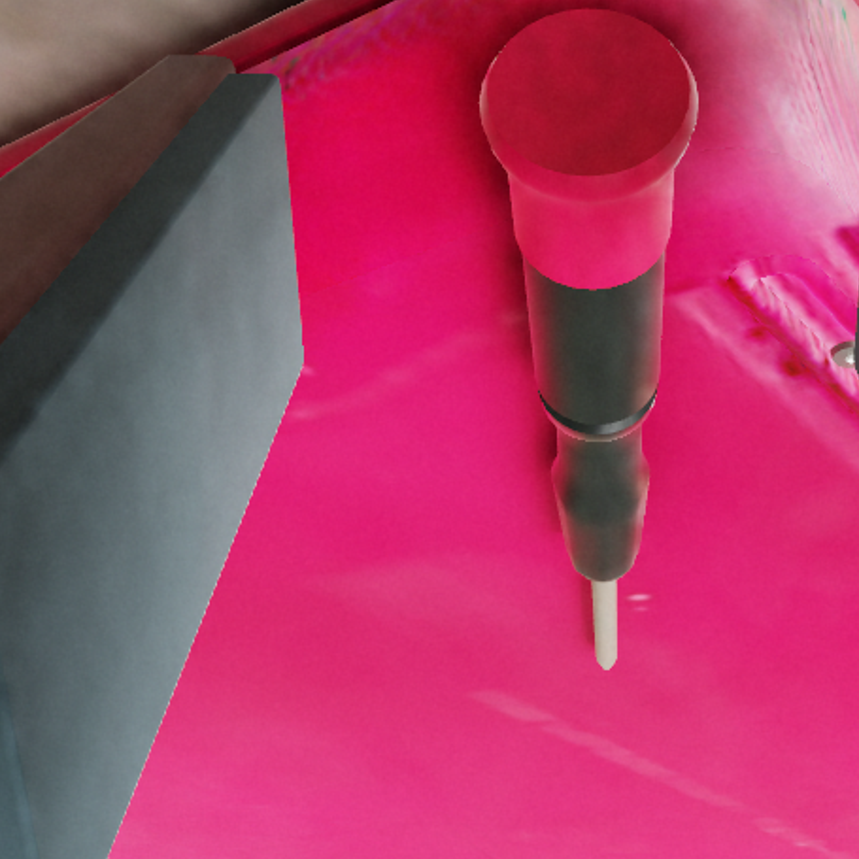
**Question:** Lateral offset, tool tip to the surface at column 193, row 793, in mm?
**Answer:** left by 69

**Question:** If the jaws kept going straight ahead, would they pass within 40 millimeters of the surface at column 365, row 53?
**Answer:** Yes.

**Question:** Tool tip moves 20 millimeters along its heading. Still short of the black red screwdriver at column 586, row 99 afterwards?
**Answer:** No.

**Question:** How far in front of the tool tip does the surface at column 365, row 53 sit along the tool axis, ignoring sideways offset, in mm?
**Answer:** 25

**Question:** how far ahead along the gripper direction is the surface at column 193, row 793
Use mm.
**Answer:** 131

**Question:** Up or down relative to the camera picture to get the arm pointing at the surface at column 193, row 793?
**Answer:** down

